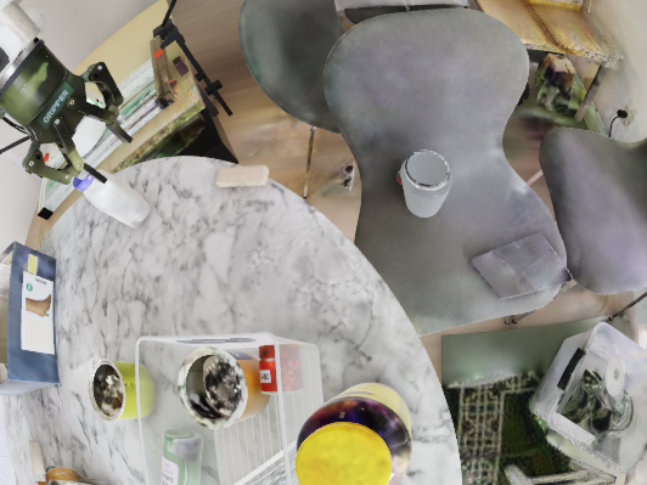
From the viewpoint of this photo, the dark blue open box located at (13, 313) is 36.4 centimetres away.
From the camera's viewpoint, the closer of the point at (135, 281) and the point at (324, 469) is the point at (324, 469).
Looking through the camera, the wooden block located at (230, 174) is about 42.8 centimetres away.
